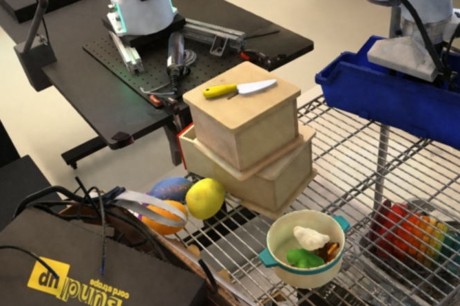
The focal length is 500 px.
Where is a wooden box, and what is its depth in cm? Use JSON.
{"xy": [220, 128], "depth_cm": 83.7}
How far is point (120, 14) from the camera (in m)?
1.321
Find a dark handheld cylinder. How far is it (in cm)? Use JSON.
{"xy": [174, 57], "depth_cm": 126.1}
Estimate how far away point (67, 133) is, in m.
2.520
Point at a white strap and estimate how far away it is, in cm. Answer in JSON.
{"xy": [133, 198], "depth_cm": 67.8}
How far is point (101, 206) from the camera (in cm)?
60.1
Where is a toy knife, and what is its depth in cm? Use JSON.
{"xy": [243, 89], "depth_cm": 85.2}
